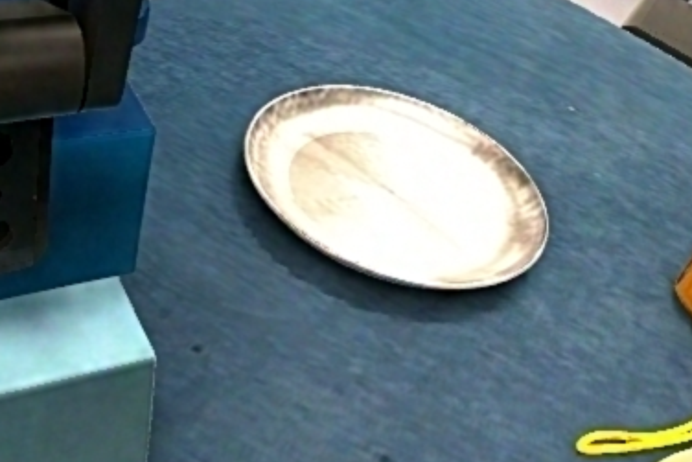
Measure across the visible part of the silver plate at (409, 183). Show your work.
Real size ≈ 13.8 cm
Edges: (248, 125), (542, 251)
Apparent size = √((542 − 248)² + (251 − 125)²) = 320 px
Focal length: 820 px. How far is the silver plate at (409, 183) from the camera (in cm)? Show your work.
Depth = focal length × real size / apparent size = 820 × 13.8 / 320 = 35.4 cm
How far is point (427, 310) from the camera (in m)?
0.316
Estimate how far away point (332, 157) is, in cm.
36.1
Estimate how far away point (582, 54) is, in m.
0.565
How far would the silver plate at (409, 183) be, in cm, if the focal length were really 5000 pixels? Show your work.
Depth = focal length × real size / apparent size = 5000 × 13.8 / 320 = 215.6 cm
